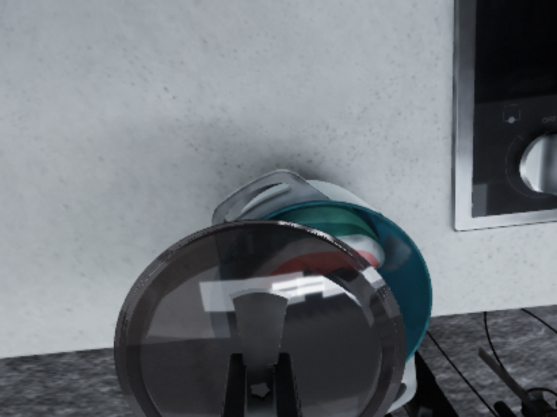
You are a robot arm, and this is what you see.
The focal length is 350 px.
<question>For alignment with the stove knob @ (537, 164), what lateral step should the arm take?
[A] right 7.2 inches
[B] left 7.2 inches</question>
<answer>[A]</answer>
<question>Determine the axial distance between the fingertips and the stove knob @ (537, 164).
[A] 4.7 inches
[B] 2.5 inches</question>
<answer>[A]</answer>
<question>In the hand cam, gripper up or down to aim squarely at the stove knob @ (537, 164)?
[A] down
[B] up</question>
<answer>[B]</answer>
